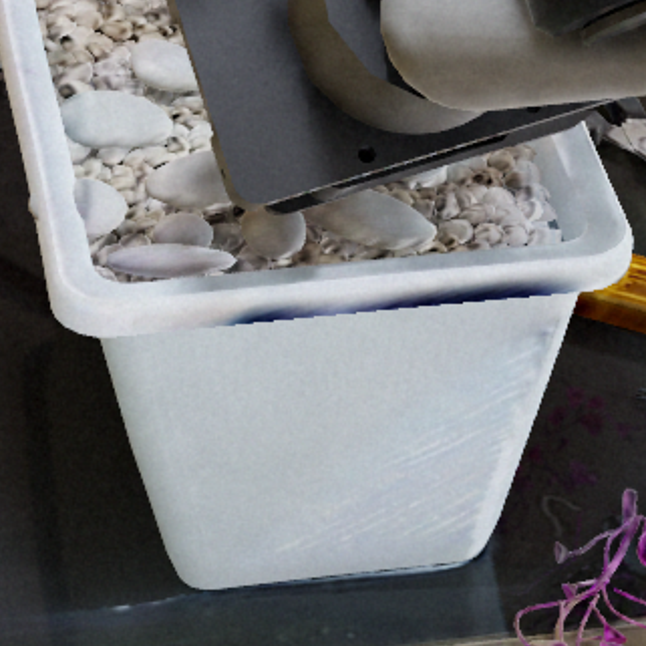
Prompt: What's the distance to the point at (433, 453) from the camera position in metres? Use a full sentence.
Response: The point at (433, 453) appears at a camera distance of 0.805 m.

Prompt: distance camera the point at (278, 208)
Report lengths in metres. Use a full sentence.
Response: The estimated depth of the point at (278, 208) from the camera is 0.704 m.

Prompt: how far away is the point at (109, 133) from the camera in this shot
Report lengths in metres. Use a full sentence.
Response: The range from the camera to the point at (109, 133) is 0.792 m.

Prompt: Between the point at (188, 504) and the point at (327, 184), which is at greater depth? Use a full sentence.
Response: Looking at the point at (188, 504) and the point at (327, 184), the one further back is the point at (188, 504).

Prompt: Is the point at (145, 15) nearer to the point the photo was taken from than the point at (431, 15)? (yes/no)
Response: no

